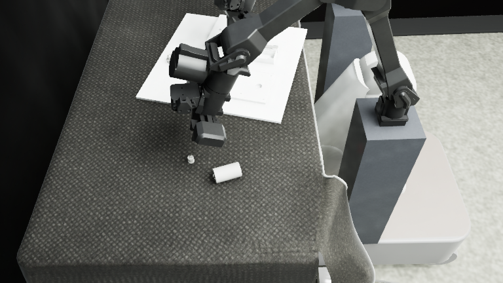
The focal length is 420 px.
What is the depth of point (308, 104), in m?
1.07
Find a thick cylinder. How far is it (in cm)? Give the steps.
Location: (233, 169)
Endpoints: (212, 176), (240, 168)
Size in the image = √((240 - 212)² + (176 - 168)²) = 29 px
Actual size ≈ 6.3 cm
Depth = focal length × actual size / size in the image = 420 × 6.3 / 29 = 91.2 cm
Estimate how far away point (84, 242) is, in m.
0.84
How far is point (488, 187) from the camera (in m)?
1.82
